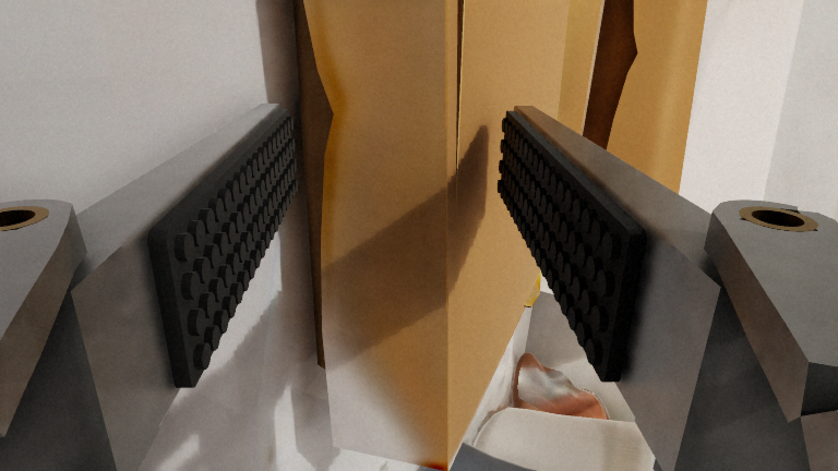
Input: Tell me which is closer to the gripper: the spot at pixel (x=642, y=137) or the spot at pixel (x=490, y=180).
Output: spot at pixel (x=490, y=180)
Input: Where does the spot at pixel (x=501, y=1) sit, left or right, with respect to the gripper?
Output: right
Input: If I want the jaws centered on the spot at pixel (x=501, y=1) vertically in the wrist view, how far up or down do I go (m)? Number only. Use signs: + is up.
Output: 0.032
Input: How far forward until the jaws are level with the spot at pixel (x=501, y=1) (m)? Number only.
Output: 0.014
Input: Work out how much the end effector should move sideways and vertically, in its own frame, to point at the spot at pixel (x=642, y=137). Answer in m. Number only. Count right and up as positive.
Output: [0.107, -0.023]
